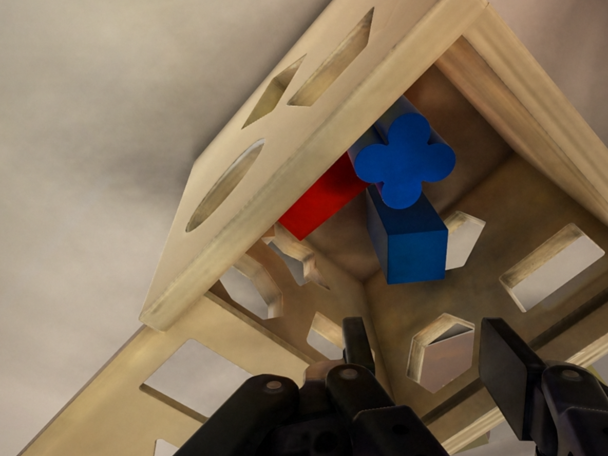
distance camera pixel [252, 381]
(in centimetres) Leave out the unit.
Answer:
11.7
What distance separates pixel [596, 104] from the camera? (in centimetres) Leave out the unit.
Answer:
28.5
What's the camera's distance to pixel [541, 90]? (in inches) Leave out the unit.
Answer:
5.2
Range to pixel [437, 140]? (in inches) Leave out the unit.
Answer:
8.1
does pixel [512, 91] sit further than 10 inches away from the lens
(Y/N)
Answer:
N.
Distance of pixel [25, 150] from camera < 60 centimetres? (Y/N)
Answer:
Y.
